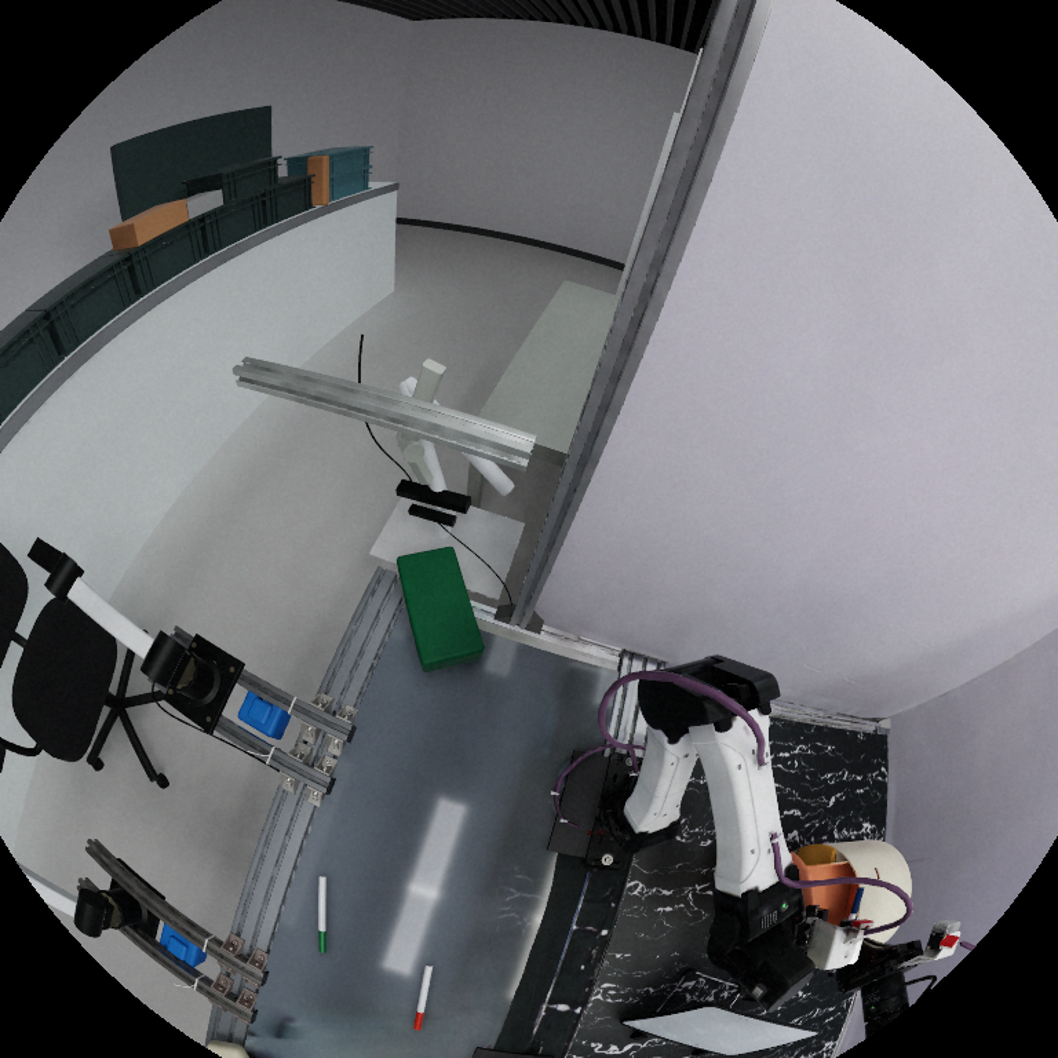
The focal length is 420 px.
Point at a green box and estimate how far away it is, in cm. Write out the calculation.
Location: (440, 615)
Edge pixels: (407, 615), (469, 600)
Size in pixels = √((469 - 407)² + (615 - 600)²) = 64 px
True size ≈ 10.9 cm
Depth = focal length · true size / size in pixels = 420 · 10.9 / 64 = 71.5 cm
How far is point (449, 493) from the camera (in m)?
0.738
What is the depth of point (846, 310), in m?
0.236
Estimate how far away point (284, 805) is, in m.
0.498
